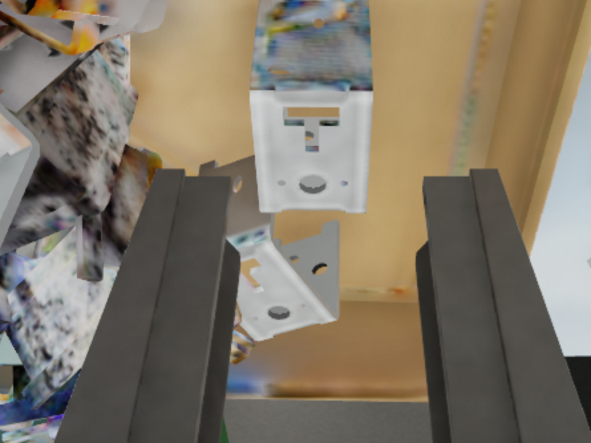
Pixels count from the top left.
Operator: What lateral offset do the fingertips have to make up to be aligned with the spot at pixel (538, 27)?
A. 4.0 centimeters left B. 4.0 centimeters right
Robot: B.
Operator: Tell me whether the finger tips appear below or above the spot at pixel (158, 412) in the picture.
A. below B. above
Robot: B.
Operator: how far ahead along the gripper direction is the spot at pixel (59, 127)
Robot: 0.8 centimeters
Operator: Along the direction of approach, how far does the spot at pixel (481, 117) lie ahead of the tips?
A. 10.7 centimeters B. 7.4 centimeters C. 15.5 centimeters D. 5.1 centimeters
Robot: D.
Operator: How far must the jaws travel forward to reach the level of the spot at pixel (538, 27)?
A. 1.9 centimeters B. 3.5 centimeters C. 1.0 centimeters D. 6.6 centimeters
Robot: B.
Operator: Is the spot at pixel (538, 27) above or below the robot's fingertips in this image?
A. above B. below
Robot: A.
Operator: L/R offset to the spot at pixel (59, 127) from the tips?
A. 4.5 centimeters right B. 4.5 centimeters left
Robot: B.
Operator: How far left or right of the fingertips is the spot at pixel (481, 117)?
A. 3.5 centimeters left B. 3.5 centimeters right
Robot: B.
